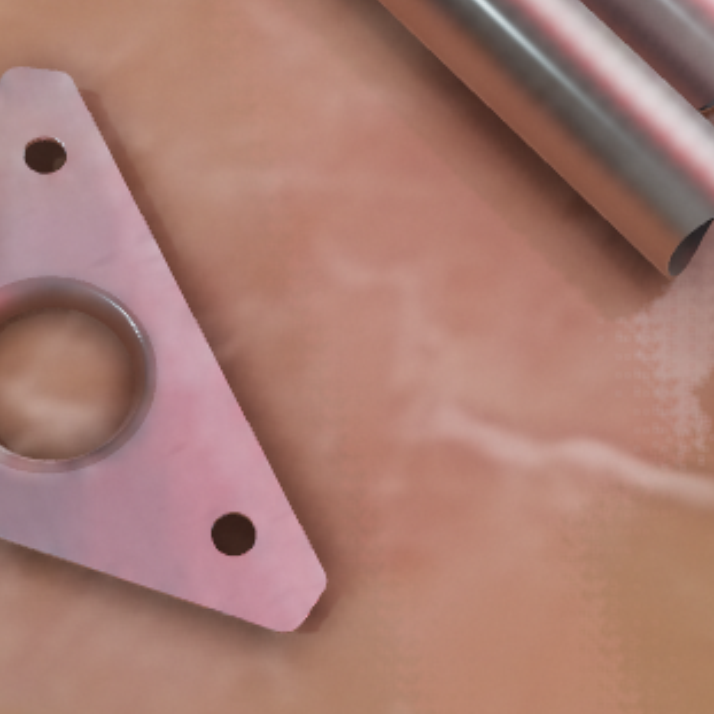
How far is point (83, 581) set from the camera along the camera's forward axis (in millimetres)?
252

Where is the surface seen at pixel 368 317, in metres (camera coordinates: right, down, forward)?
(0.003, -0.009, 0.286)

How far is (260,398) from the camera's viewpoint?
27.4cm

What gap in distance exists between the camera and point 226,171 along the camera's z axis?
294 mm

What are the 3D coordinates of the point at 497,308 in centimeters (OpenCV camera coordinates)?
(3.3, -1.1, 29.2)

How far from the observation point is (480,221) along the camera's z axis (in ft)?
0.986

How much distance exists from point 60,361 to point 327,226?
70mm

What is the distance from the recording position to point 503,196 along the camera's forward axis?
0.304 metres

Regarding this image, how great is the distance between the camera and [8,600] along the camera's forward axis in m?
0.249

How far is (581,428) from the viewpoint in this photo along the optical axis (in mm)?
285

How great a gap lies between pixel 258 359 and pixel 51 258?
0.163ft

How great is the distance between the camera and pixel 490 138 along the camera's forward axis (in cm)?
31.0

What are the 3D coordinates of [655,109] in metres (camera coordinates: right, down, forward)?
(0.067, -0.056, 0.282)

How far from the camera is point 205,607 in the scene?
248mm
